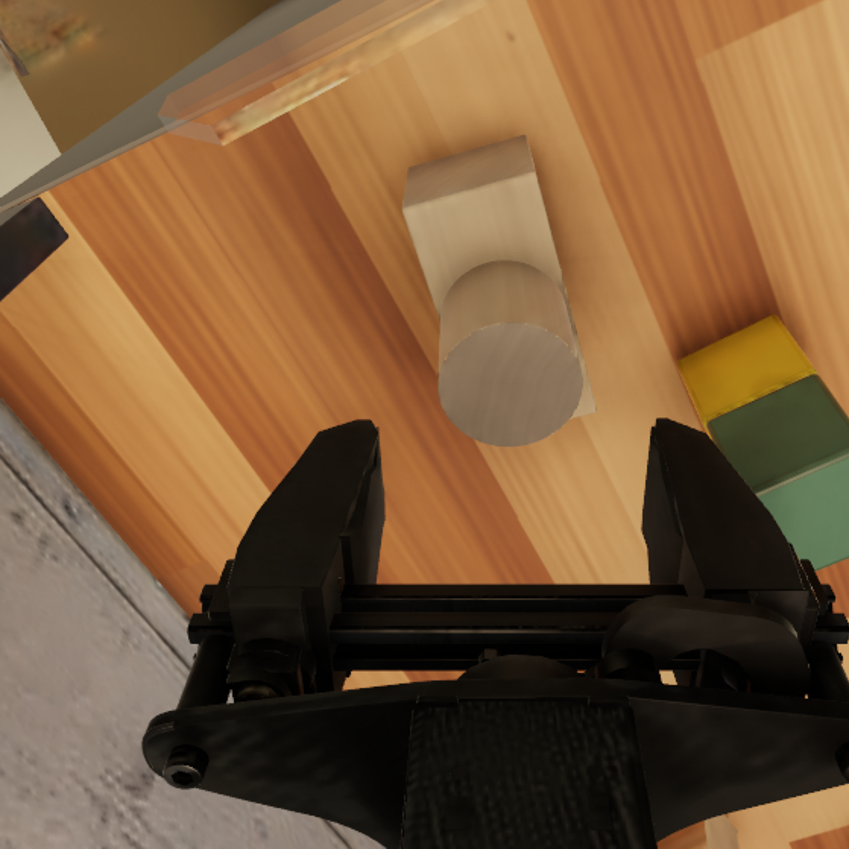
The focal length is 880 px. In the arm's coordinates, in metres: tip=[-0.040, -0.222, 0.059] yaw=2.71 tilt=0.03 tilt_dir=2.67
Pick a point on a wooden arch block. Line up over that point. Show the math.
Wooden arch block: at (491, 210)
Going straight down, the gripper lands at: (502, 380)
Error right in the image ≈ -0.003 m
Error up in the image ≈ 0.042 m
Image right, in the arm's axes = (cos(yaw), sin(yaw)) = (cos(2.71), sin(2.71)) = (-0.908, 0.418)
Image up, in the arm's axes = (-sin(yaw), cos(yaw)) = (-0.418, -0.908)
Move = error right * image right + error up * image up = -0.003 * (-0.908, 0.418) + 0.042 * (-0.418, -0.908) = (-0.015, -0.039) m
Goal = tip + move = (-0.040, -0.222) + (-0.015, -0.039) = (-0.055, -0.261) m
Length of the move = sqrt((-0.015)^2 + (-0.039)^2) = 0.042 m
Lined up before moving (within 0.02 m)? 0.042 >= 0.02, so no
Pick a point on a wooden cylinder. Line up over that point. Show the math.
Wooden cylinder: at (485, 318)
Going straight down, the gripper lands at: (502, 380)
Error right in the image ≈ -0.005 m
Error up in the image ≈ 0.030 m
Image right, in the arm's axes = (cos(yaw), sin(yaw)) = (cos(2.71), sin(2.71)) = (-0.908, 0.418)
Image up, in the arm's axes = (-sin(yaw), cos(yaw)) = (-0.418, -0.908)
Move = error right * image right + error up * image up = -0.005 * (-0.908, 0.418) + 0.030 * (-0.418, -0.908) = (-0.008, -0.029) m
Goal = tip + move = (-0.040, -0.222) + (-0.008, -0.029) = (-0.048, -0.251) m
Length of the move = sqrt((-0.008)^2 + (-0.029)^2) = 0.030 m
Lined up before moving (within 0.02 m)? 0.030 >= 0.02, so no
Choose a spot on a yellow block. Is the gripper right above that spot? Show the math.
Yellow block: at (778, 365)
Going straight down, the gripper lands at: (502, 380)
Error right in the image ≈ 0.066 m
Error up in the image ≈ 0.000 m
Image right, in the arm's axes = (cos(yaw), sin(yaw)) = (cos(2.71), sin(2.71)) = (-0.908, 0.418)
Image up, in the arm's axes = (-sin(yaw), cos(yaw)) = (-0.418, -0.908)
Move = error right * image right + error up * image up = 0.066 * (-0.908, 0.418) + 0.000 * (-0.418, -0.908) = (-0.060, 0.028) m
Goal = tip + move = (-0.040, -0.222) + (-0.060, 0.028) = (-0.100, -0.194) m
Length of the move = sqrt((-0.060)^2 + 0.028^2) = 0.066 m
Lined up (within 0.02 m)? 0.066 >= 0.02, so no
